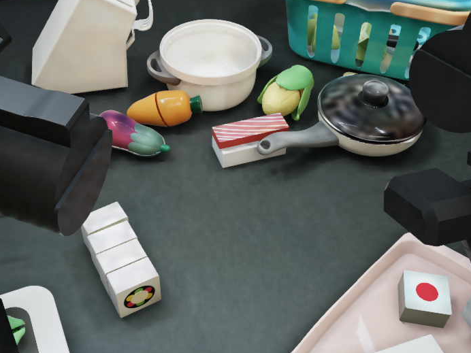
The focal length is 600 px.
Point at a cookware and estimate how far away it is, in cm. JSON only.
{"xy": [365, 103], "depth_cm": 63.5}
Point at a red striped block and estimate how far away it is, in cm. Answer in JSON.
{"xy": [230, 136], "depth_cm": 61.3}
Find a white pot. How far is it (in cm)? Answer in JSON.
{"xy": [223, 61], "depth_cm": 75.3}
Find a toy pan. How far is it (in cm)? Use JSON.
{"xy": [318, 139], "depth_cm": 62.4}
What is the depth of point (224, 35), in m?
0.73
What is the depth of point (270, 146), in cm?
59.8
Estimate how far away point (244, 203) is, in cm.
59.5
